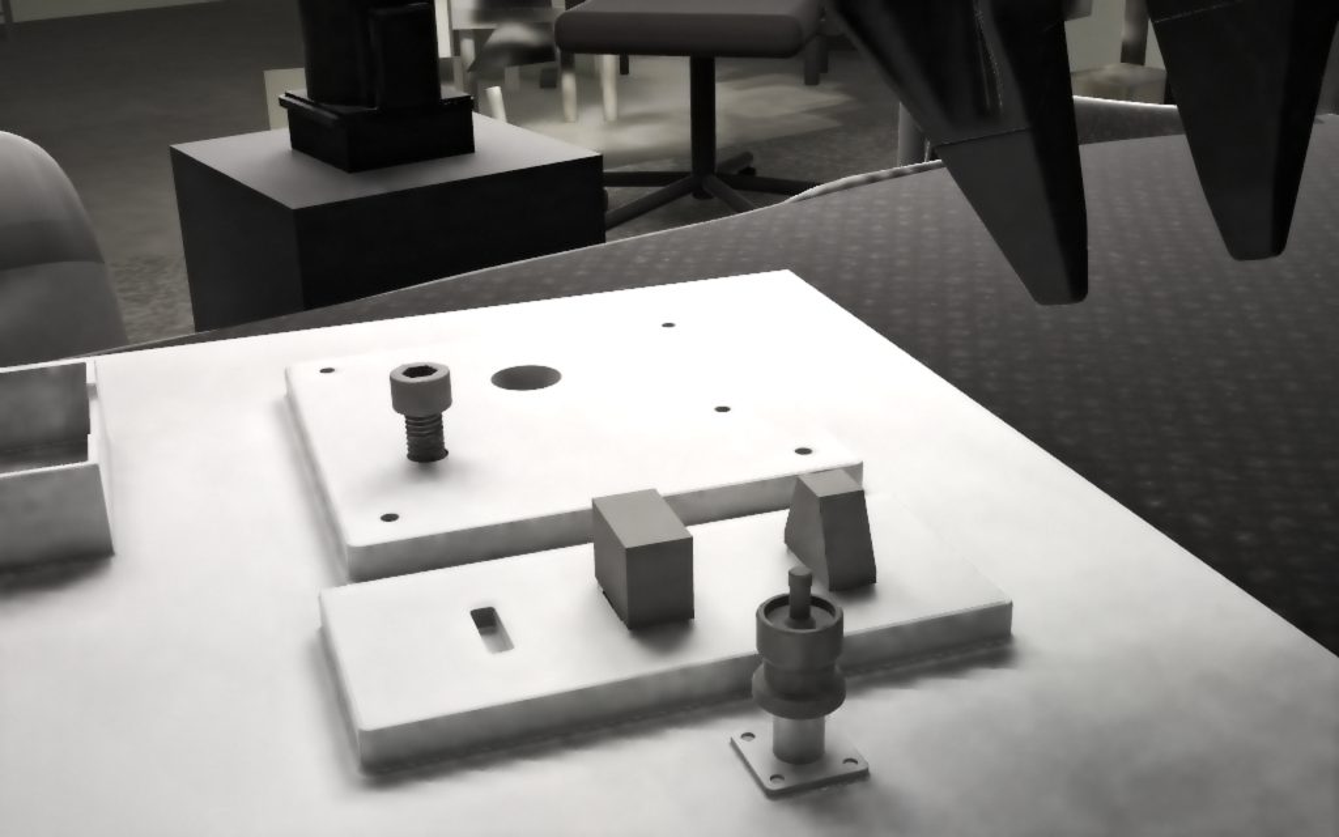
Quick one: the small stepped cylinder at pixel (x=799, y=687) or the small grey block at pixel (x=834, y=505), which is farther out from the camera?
The small grey block, by depth.
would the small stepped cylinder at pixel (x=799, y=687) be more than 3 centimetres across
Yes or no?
No.
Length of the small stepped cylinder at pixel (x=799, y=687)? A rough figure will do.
That's around 2 centimetres.
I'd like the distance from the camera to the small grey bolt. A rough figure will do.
Looks like 34 centimetres.
